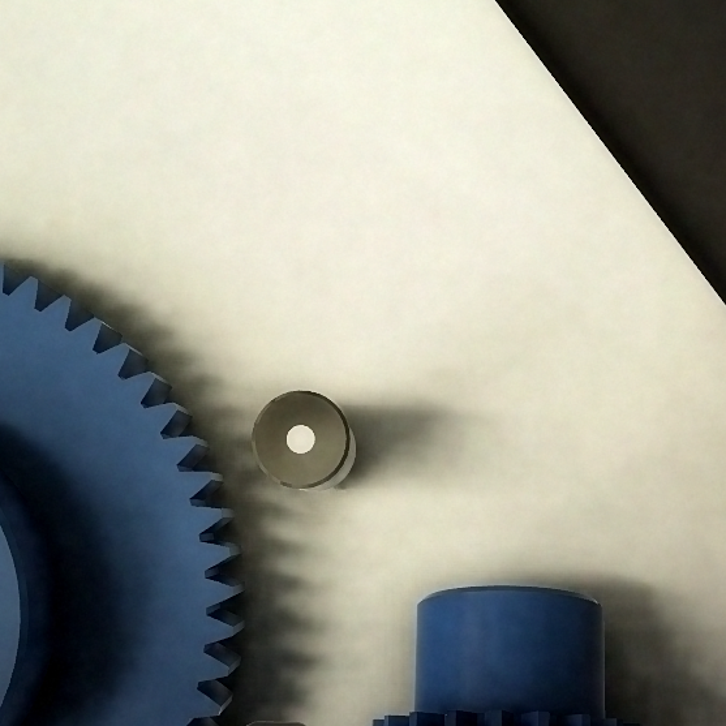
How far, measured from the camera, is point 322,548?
13.9 cm

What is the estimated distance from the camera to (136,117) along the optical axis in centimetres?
14.3

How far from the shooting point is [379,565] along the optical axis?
0.14 m

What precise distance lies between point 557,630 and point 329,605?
0.081ft

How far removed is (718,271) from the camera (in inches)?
5.79

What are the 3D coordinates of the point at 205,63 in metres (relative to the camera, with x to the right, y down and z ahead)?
(-0.015, -0.028, 0.144)

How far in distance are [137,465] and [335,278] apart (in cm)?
2.6

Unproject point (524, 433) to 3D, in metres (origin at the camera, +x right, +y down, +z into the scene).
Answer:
(0.015, 0.006, 0.140)

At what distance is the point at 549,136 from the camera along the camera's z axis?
142 millimetres

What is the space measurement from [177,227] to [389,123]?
0.071 ft

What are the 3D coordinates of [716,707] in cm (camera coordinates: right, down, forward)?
(3.1, 3.0, 13.7)

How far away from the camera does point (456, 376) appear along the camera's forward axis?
0.461 feet

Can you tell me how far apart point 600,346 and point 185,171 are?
0.135 feet

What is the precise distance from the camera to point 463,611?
123 mm

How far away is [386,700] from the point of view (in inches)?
5.42

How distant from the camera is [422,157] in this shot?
0.467ft
